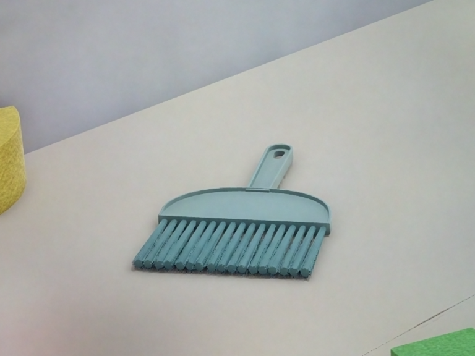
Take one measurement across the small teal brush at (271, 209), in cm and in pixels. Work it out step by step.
True span ≈ 11.6 cm
Endpoints: (163, 205), (331, 212)
Span in pixels = √((331 − 163)² + (212 − 205)²) = 168 px
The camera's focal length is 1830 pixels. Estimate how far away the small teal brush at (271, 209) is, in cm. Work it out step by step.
Depth = focal length × true span ÷ span in pixels = 1830 × 11.6 ÷ 168 = 126.4 cm
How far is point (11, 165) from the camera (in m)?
1.283
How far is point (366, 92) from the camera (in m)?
1.460
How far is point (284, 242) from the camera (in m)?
1.192
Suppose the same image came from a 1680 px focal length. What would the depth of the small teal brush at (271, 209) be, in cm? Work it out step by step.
Depth = focal length × true span ÷ span in pixels = 1680 × 11.6 ÷ 168 = 116.0 cm
